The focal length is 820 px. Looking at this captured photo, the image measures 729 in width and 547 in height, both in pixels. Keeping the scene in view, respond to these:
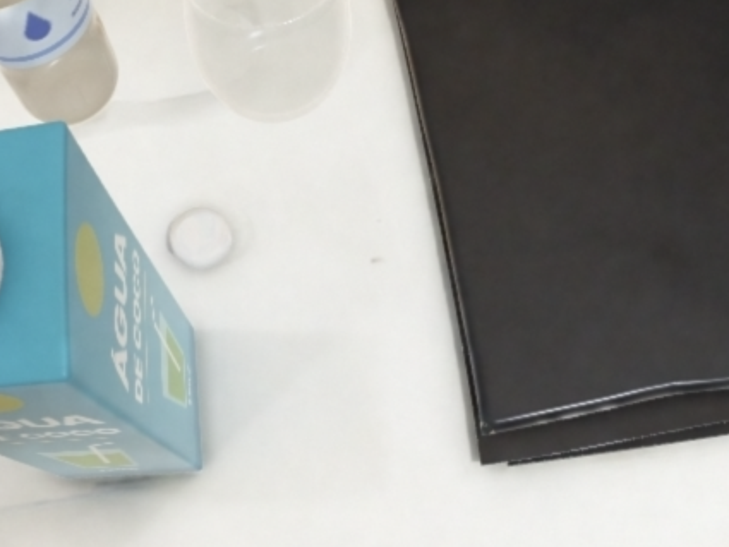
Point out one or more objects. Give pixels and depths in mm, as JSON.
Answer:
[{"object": "teal coconut water carton", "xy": [14, 383], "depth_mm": 204}, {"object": "black poly mailer", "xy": [661, 184], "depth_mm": 434}]

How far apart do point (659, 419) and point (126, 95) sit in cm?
34.9

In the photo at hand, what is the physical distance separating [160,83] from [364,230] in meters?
0.155

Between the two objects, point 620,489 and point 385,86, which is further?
point 385,86

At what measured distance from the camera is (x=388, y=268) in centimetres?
42.7

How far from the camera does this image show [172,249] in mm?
430

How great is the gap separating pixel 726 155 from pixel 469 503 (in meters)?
0.250

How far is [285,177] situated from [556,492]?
220 mm

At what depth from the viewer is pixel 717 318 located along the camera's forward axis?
405 millimetres

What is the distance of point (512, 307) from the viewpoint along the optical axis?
1.335 ft

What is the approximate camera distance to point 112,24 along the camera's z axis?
1.589 ft

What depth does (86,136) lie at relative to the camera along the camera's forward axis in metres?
0.455

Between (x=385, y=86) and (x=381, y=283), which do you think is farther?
(x=385, y=86)

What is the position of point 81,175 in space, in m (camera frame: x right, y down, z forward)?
(-0.084, -0.031, 0.233)

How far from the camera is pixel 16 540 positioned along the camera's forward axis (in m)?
0.373

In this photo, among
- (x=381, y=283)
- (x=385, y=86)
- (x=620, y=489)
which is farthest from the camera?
(x=385, y=86)

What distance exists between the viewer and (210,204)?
0.439m

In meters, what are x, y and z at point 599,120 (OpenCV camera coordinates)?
(0.132, -0.088, 0.447)
